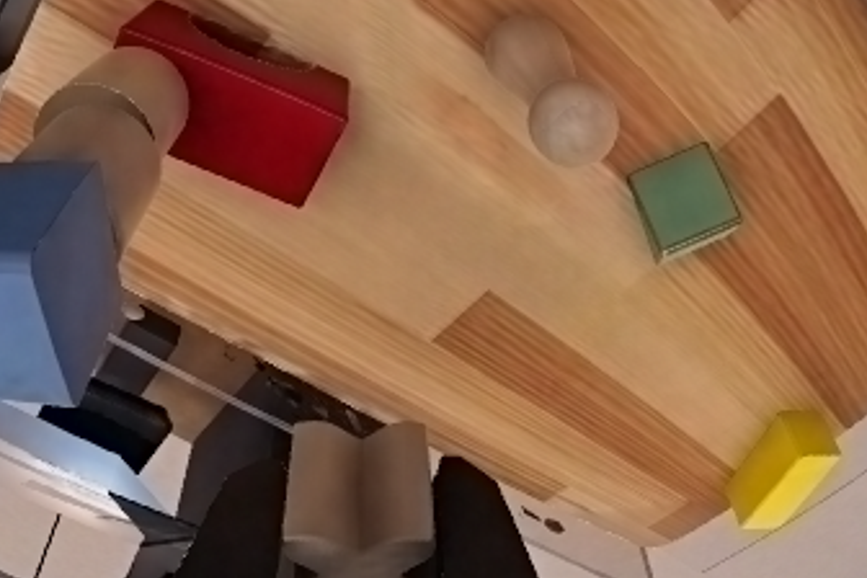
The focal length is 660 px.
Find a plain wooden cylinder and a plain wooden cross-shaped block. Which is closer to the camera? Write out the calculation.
Plain wooden cylinder: at (143, 70), depth ≈ 13.0 cm
Plain wooden cross-shaped block: at (357, 535), depth ≈ 10.5 cm
Depths: 10.5 < 13.0
Closer to the camera: plain wooden cross-shaped block
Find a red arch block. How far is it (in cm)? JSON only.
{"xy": [246, 112], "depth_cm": 15.2}
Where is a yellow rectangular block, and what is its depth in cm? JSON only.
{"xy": [788, 478], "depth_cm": 26.2}
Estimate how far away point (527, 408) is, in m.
0.268
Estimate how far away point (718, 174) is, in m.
0.184
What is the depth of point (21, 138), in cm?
18.5
